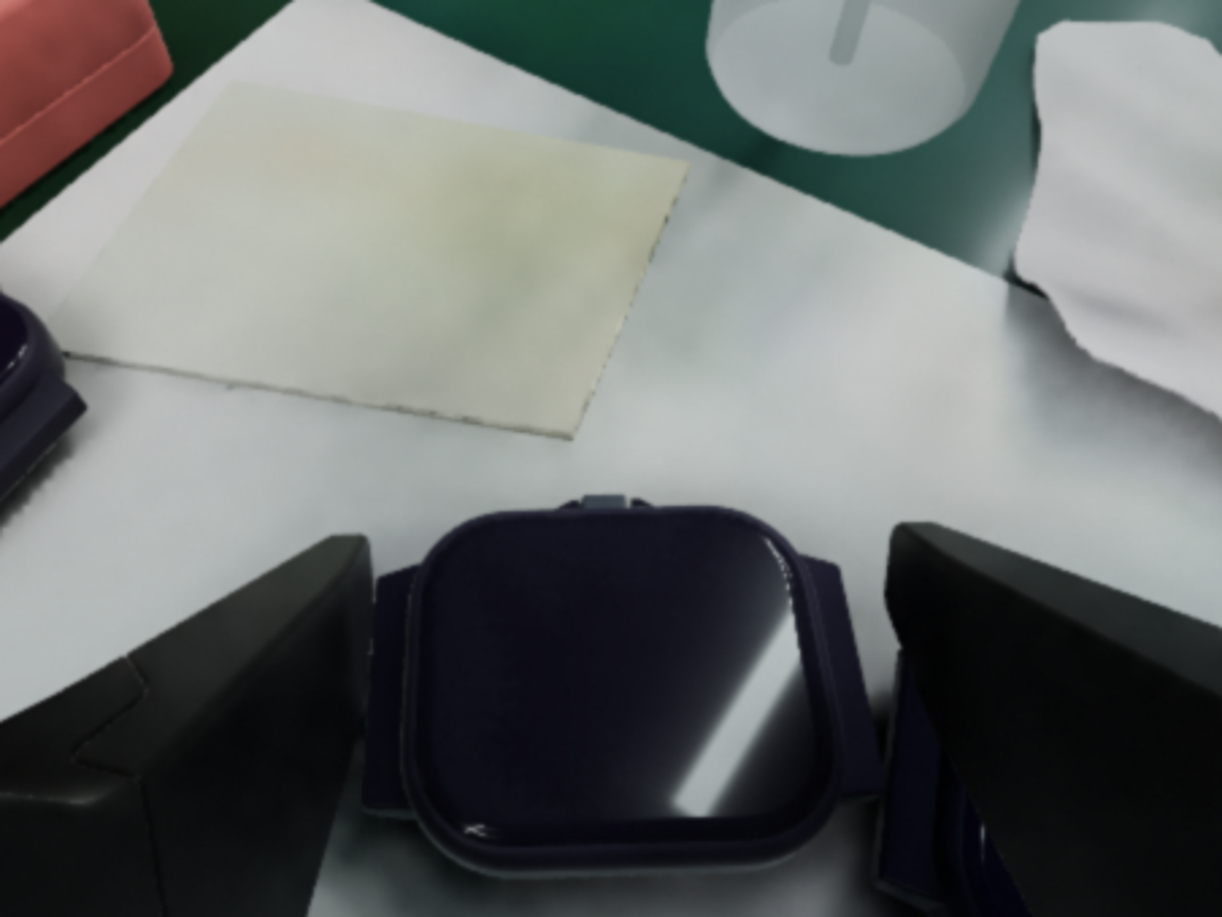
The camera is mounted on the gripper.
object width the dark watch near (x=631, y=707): 0.061 metres.
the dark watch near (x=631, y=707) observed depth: 0.112 metres.
